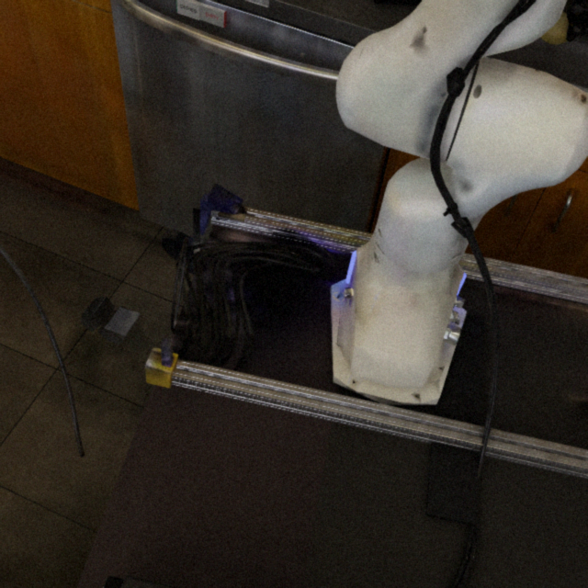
hey which is further back, the spot at pixel <38, 96> or the magnet sign at <198, 10>
spot at pixel <38, 96>
Which is further off, the spot at pixel <463, 128> or the spot at pixel <343, 385>?
spot at pixel <343, 385>
depth check: the spot at pixel <518, 101> vs the spot at pixel <400, 261>, which is farther
spot at pixel <400, 261>
Need depth of the spot at pixel <213, 7> from the camera. I need it in mm. Leave out the unit.
1336
